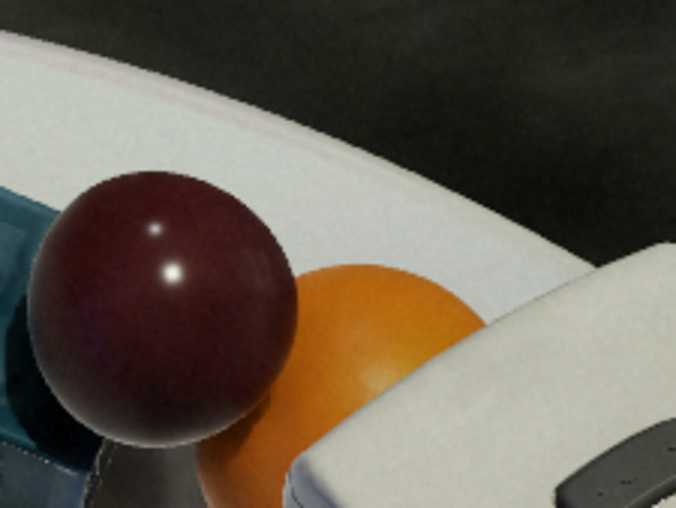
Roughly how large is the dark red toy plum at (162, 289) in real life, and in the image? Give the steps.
Actual span ≈ 5.4 cm
Opposite edges: (162, 172), (162, 447)
Apparent span = 447 - 172 = 275 px
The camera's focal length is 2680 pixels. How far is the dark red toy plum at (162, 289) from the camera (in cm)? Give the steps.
Distance = focal length · actual span / apparent span = 2680 · 5.4 / 275 = 52.6 cm
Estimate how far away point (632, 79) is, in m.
1.92
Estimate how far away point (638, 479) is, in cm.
32.4
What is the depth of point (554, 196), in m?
1.88
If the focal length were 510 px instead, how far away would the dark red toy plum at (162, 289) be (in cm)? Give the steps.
Distance = focal length · actual span / apparent span = 510 · 5.4 / 275 = 10.0 cm
